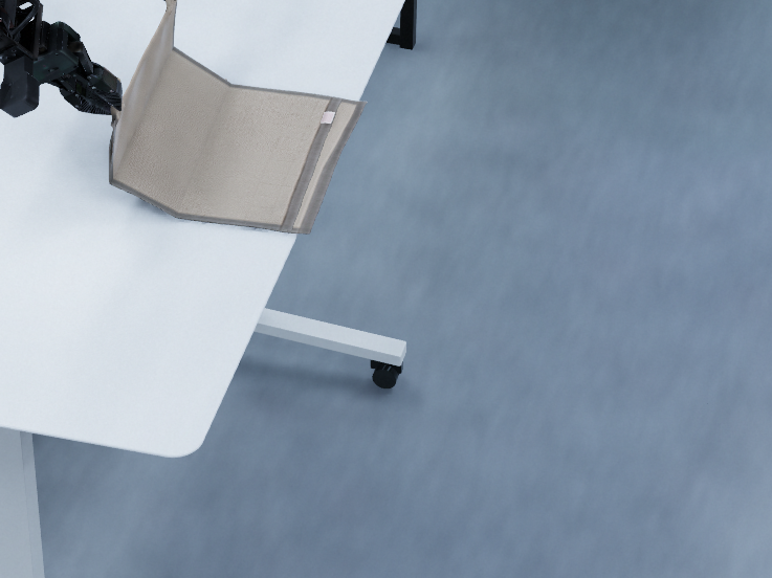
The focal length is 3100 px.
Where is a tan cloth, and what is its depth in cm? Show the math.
Location: (252, 154)
Opposite edges: (129, 83), (329, 182)
Size in pixels = √((329 - 129)² + (182 - 83)²) = 223 px
Physical size ≈ 32.0 cm
Depth = focal length · physical size / size in pixels = 3100 · 32.0 / 223 = 444.8 cm
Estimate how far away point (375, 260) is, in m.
5.58
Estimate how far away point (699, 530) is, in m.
5.00
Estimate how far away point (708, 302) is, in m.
5.48
